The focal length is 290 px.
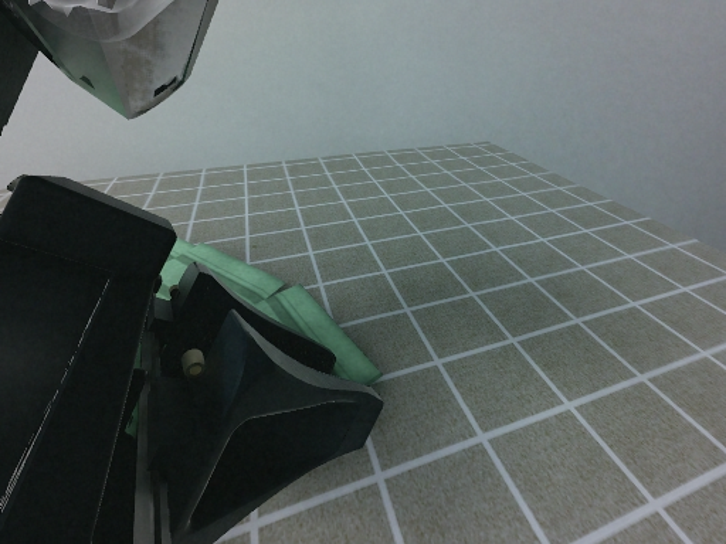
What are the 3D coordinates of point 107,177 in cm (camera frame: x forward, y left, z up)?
(34.1, 29.9, 11.0)

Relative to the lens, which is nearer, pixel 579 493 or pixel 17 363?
pixel 17 363

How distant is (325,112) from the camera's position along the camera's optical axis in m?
0.369

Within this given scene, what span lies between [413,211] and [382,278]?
105 millimetres

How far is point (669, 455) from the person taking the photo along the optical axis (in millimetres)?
122

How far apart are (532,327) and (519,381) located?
41 mm

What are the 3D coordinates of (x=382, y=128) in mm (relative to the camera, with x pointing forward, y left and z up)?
(402, -26, 198)

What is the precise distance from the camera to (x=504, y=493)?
0.363 ft

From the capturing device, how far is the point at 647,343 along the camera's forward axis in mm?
165

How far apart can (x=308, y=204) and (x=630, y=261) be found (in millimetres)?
275

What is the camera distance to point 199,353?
0.070 meters

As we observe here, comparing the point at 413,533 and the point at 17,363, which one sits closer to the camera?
the point at 17,363

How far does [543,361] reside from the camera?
15.5 centimetres

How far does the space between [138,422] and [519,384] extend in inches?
6.02

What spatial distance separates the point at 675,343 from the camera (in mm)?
165

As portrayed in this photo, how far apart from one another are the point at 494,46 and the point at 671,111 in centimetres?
43.4

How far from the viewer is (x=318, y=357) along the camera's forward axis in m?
0.133

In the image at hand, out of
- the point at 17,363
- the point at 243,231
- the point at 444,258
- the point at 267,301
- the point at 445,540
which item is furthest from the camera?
the point at 243,231

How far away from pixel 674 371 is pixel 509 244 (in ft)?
0.403

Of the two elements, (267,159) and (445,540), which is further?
(267,159)

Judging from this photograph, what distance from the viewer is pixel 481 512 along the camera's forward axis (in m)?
0.107

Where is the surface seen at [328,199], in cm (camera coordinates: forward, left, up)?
(30.3, 3.6, 7.6)

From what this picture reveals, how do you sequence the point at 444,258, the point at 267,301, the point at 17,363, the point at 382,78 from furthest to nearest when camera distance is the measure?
the point at 382,78 > the point at 444,258 > the point at 267,301 > the point at 17,363
